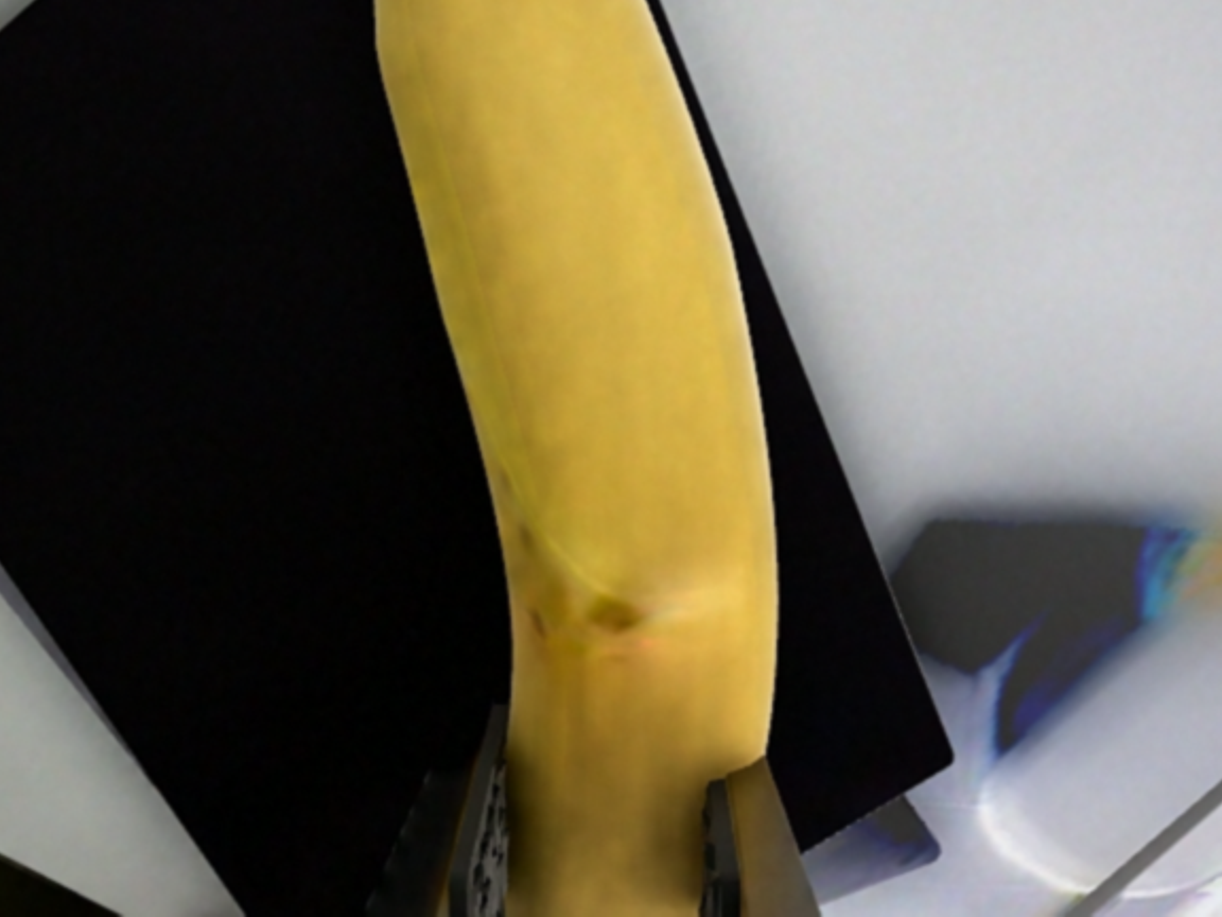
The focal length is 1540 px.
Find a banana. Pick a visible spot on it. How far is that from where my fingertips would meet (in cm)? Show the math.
Where the fingertips would meet: pixel (603, 782), depth ≈ 20.8 cm
Banana: pixel (514, 64), depth ≈ 14.5 cm
Ahead = object depth - fingertip depth = 14.5 - 20.8 = -6.3 cm
Right of the fingertips ≈ -0.7 cm
Down from the fingertips ≈ -8.3 cm
Total distance = √(ahead² + right² + down²) = √((-6.3)² + (-0.7)² + (-8.3)²) = 10.4 cm
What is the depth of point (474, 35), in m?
0.144
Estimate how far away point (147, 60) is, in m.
0.204
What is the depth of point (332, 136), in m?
0.210
